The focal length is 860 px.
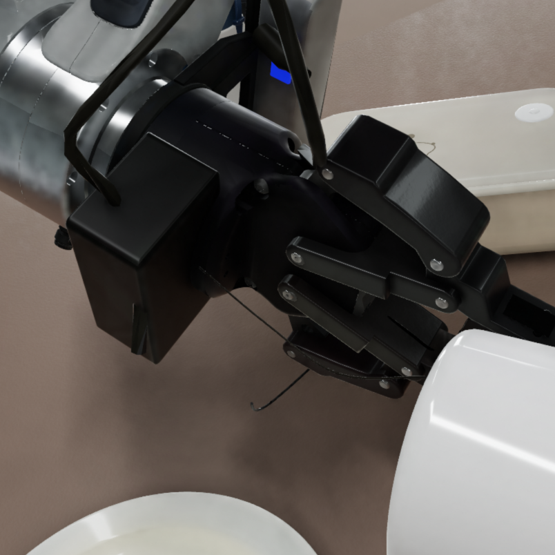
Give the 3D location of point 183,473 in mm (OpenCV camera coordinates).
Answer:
(-52, 108, 480)

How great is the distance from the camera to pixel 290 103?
0.389 metres

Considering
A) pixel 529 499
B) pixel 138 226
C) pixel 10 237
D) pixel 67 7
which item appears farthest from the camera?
pixel 10 237

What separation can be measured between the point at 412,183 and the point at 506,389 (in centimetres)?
8.1

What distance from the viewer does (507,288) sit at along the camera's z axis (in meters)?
0.311

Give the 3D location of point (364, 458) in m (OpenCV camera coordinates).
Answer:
(0.046, 0.096, 0.459)

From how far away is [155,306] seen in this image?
322 mm

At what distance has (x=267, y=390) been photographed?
51.6 centimetres

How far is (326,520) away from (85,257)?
0.200 metres

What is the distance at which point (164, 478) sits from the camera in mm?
480

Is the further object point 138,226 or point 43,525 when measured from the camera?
point 43,525

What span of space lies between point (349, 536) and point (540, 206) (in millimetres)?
237

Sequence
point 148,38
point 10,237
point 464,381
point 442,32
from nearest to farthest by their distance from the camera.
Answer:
point 464,381
point 148,38
point 10,237
point 442,32

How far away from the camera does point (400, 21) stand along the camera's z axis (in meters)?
0.921

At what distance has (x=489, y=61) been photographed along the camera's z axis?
2.611ft

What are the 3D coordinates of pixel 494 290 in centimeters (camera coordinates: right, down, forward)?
(7.6, 0.5, 30.1)

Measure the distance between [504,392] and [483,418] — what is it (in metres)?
0.010

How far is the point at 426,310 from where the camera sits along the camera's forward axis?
1.169 ft

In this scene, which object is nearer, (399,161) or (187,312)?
(399,161)

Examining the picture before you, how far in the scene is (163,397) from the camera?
0.532 metres

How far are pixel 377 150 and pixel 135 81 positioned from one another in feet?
0.359

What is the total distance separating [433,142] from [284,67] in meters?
0.242

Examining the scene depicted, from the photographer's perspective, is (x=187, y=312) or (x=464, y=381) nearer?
(x=464, y=381)
